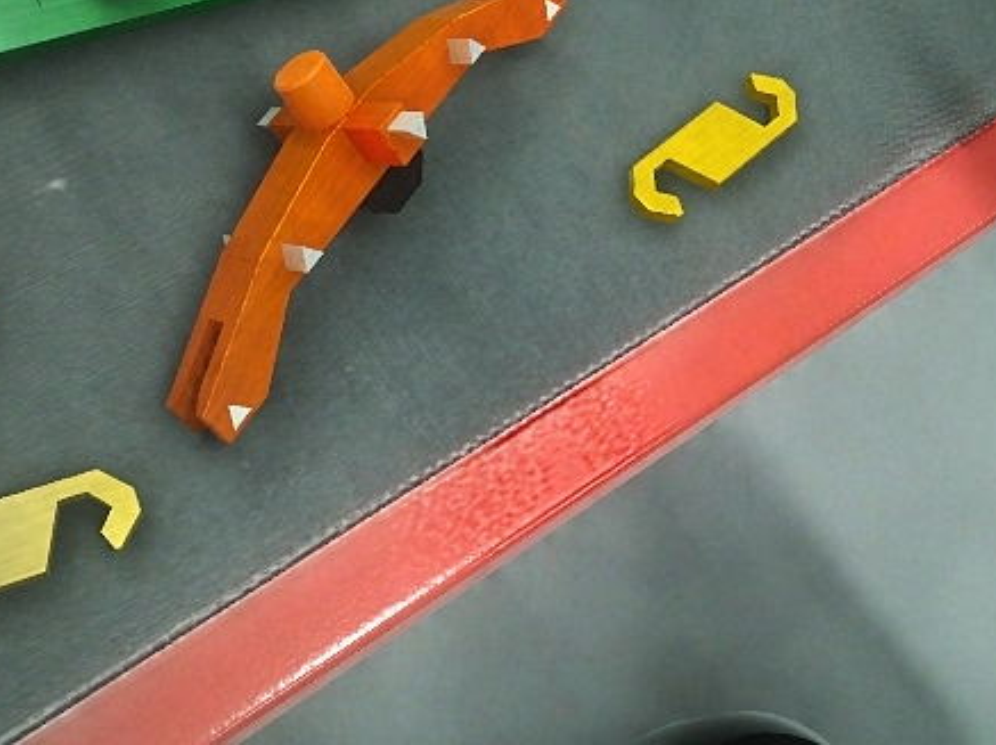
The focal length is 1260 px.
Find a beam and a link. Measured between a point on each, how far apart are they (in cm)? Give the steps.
Beam: pixel (327, 151), depth ≈ 37.6 cm
Link: pixel (725, 144), depth ≈ 45.0 cm
Gap in the image plane ≈ 13.0 cm
Depth gap = 45.0 - 37.6 = 7.4 cm
Distance = √(gap in the image plane² + depth gap²) = √(13.0² + 7.4²) = 15.0 cm
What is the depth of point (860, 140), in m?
0.475
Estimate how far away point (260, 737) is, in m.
1.086
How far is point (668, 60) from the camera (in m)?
0.467
